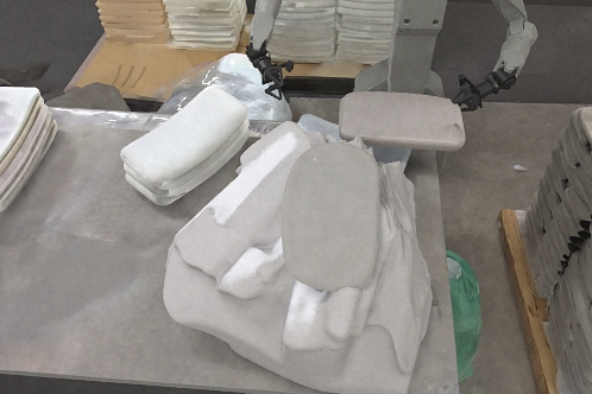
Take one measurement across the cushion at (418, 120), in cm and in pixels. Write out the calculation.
Actual span: about 44.0 cm
Endpoints: (338, 115), (463, 124)
Apparent span = sqrt((463 - 338)^2 + (124 - 115)^2) = 125 px
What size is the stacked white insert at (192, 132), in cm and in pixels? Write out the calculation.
Actual span: about 45.3 cm
Endpoints: (137, 173), (238, 99)
Apparent span = sqrt((238 - 137)^2 + (173 - 99)^2) = 125 px
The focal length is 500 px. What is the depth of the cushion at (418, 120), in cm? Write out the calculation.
Depth = focal length * actual span / apparent span = 500 * 44.0 / 125 = 176.0 cm
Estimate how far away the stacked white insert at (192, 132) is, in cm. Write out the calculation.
Depth = focal length * actual span / apparent span = 500 * 45.3 / 125 = 181.2 cm
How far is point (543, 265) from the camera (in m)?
2.184
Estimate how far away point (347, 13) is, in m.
3.032
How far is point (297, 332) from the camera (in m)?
1.172
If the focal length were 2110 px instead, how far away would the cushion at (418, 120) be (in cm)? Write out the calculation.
Depth = focal length * actual span / apparent span = 2110 * 44.0 / 125 = 742.7 cm
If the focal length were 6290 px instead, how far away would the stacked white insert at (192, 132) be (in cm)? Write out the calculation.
Depth = focal length * actual span / apparent span = 6290 * 45.3 / 125 = 2279.5 cm
